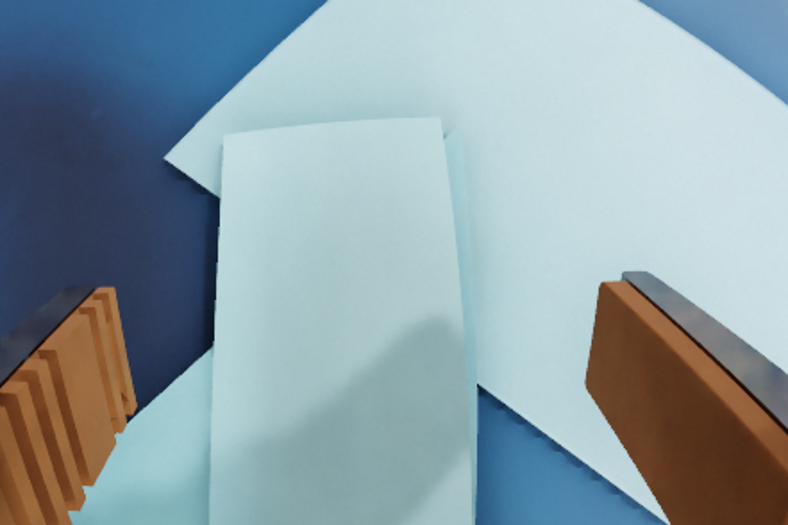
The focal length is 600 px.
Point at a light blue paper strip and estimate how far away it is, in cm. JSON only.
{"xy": [311, 275], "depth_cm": 9.7}
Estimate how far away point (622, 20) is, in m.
0.121
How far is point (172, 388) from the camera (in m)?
0.099
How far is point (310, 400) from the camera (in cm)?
9.0
